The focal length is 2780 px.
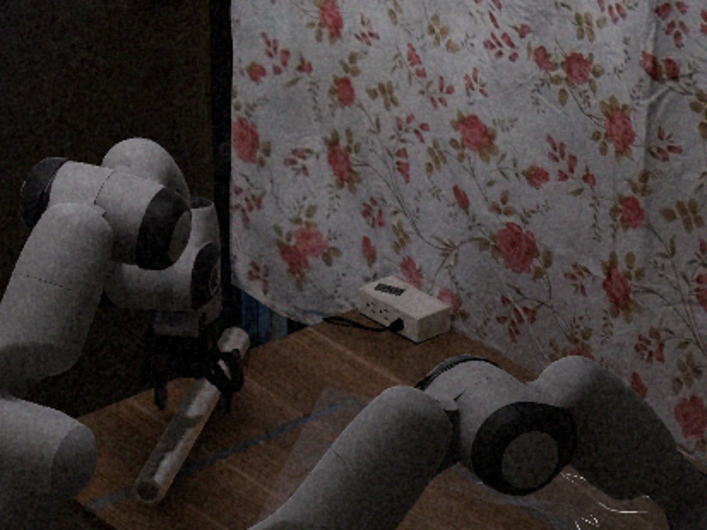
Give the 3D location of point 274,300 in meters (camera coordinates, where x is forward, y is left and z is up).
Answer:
(4.595, 0.130, -0.058)

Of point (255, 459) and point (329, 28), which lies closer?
point (255, 459)

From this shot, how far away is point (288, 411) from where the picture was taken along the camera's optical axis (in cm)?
410.0

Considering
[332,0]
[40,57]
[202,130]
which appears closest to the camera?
[332,0]

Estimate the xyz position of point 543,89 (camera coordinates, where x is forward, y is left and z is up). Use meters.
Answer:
(3.994, -0.273, 0.252)

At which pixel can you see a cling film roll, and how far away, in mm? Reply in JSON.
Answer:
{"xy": [144, 491], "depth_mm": 3880}

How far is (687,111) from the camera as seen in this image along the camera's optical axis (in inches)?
150.49

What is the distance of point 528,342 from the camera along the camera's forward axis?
419.0 cm

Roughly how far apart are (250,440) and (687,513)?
36.82 inches

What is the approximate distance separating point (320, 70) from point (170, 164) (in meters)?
0.832

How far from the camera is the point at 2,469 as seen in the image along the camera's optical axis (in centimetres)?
328.7

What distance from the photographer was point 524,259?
13.554 ft

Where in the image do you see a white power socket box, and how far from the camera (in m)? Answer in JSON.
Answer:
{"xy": [401, 313], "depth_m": 4.282}

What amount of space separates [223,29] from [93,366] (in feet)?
2.487

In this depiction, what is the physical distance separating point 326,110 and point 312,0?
0.182 m

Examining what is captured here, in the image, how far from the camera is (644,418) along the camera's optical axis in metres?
3.061

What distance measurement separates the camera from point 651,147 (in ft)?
12.694

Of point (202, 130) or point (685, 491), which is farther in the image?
point (202, 130)

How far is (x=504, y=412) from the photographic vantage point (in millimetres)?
2950
